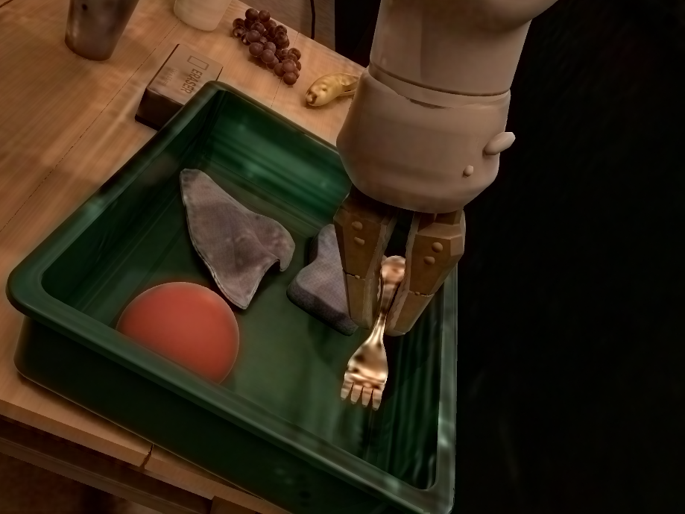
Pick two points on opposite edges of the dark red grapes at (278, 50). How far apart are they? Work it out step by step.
Real span ≈ 10.3 cm
Edge pixels: (244, 19), (300, 70)
Span in the image = √((300 - 244)² + (70 - 19)²) = 76 px
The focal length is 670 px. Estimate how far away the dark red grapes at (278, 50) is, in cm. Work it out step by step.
Distance = focal length · real span / span in the image = 670 · 10.3 / 76 = 90.8 cm
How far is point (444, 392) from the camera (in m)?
0.425
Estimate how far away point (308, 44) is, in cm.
101.5
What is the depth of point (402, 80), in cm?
34.9
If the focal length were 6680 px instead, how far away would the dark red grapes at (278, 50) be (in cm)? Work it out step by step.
Distance = focal length · real span / span in the image = 6680 · 10.3 / 76 = 905.3 cm
